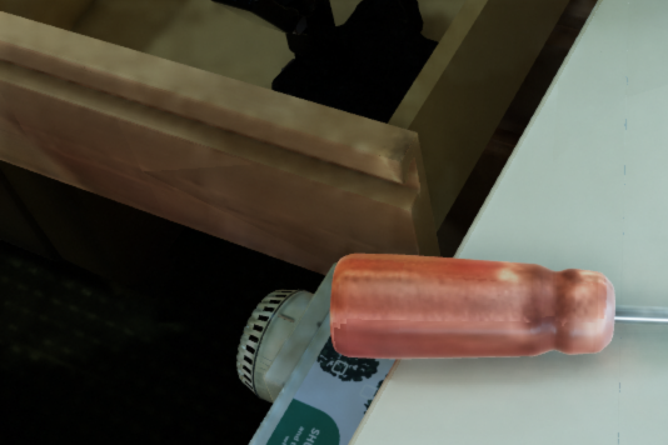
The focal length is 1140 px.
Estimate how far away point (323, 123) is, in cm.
58.7
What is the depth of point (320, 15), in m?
0.701
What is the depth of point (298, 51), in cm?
71.0
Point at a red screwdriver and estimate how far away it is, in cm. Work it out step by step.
Pixel: (541, 298)
Edges: (565, 269), (565, 353)
Apparent span = 353 - 269 = 84 px
Real span ~ 2.6 cm
Depth = focal length * real span / apparent span = 1140 * 2.6 / 84 = 35.3 cm
